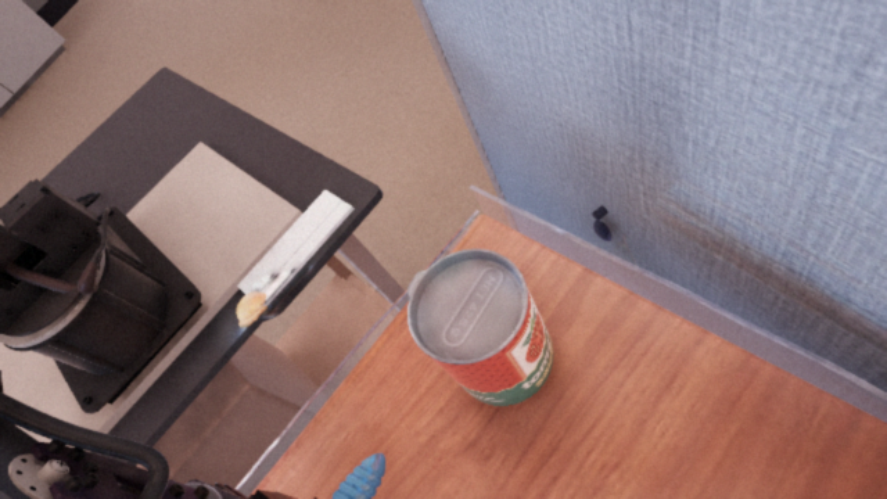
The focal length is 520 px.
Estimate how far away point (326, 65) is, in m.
1.898
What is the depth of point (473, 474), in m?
0.307
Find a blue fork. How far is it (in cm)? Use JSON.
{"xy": [370, 470], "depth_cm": 28.5}
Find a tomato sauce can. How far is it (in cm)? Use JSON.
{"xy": [485, 338], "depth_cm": 26.6}
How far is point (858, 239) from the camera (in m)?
0.267
